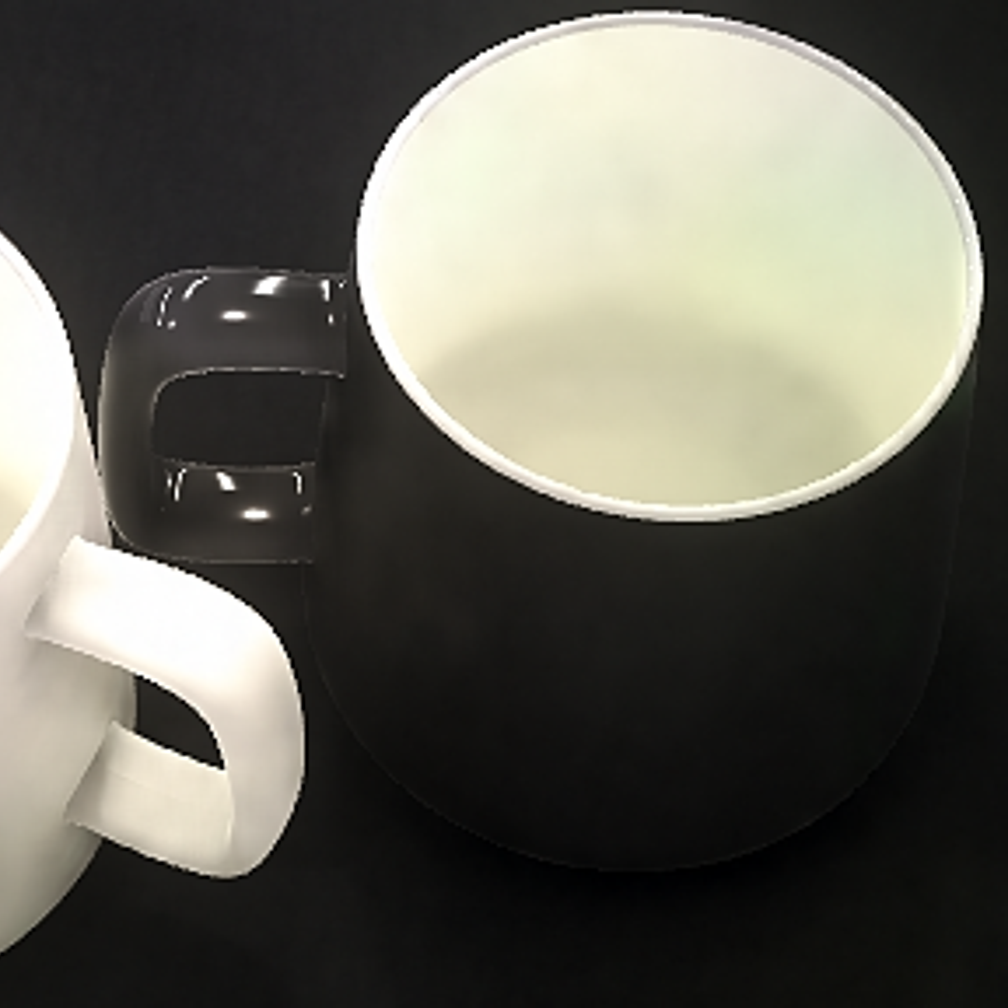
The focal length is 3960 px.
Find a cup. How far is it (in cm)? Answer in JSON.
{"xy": [642, 495], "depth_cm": 59.9}
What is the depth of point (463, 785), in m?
0.558
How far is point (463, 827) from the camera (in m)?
0.569
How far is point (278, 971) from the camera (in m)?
0.563
